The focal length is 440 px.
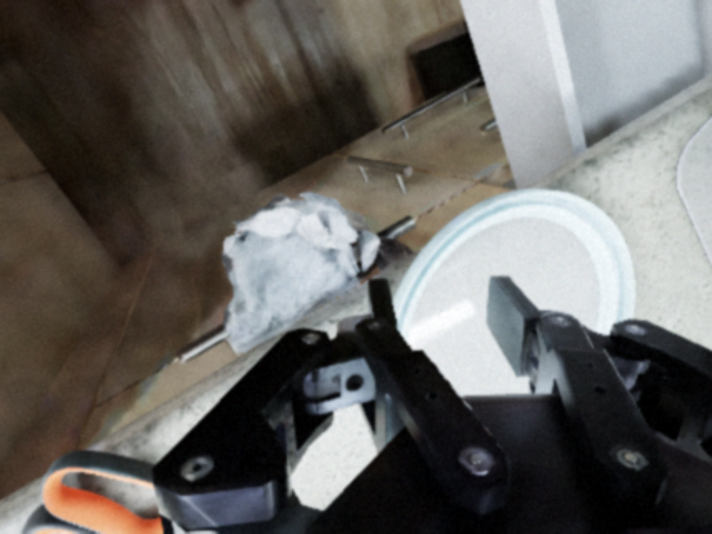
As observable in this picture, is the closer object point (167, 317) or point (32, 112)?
point (167, 317)

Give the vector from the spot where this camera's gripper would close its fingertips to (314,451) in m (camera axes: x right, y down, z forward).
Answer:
(-0.058, 0.104, 0.104)

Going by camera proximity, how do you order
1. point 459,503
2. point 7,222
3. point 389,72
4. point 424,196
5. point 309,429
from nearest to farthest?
point 459,503 → point 309,429 → point 424,196 → point 7,222 → point 389,72

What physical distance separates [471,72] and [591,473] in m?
0.950

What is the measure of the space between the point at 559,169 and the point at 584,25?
0.195 metres

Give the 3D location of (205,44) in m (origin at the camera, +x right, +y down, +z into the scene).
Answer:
(-0.323, -0.478, 0.942)

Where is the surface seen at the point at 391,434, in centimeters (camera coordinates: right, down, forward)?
(0.8, 4.0, 10.4)

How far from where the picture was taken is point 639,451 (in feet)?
0.241

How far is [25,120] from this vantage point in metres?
0.880

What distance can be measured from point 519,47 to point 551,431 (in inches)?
13.04

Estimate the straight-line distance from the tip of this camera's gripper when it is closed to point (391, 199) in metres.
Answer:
0.366

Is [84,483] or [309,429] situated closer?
[309,429]

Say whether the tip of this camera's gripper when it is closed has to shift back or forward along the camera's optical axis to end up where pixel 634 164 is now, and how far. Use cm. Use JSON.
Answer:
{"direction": "forward", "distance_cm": 12.3}

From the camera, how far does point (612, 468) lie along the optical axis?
0.230 feet

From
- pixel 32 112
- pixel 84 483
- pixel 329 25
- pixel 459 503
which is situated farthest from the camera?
pixel 329 25

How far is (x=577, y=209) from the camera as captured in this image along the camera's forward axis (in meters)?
0.284

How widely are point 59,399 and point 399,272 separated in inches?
15.32

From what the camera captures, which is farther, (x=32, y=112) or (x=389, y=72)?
(x=389, y=72)

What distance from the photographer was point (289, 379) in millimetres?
102

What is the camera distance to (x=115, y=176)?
956 millimetres

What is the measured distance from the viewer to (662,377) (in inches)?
4.74

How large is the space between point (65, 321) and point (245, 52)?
2.240 feet

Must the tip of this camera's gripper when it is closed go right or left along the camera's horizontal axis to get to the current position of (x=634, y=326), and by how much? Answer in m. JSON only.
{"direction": "right", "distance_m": 0.045}

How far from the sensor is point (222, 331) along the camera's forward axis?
323 millimetres

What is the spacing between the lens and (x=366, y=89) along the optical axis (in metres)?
1.075

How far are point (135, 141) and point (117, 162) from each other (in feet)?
0.202

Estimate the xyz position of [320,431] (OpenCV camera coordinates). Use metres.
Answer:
(-0.010, 0.046, 0.122)
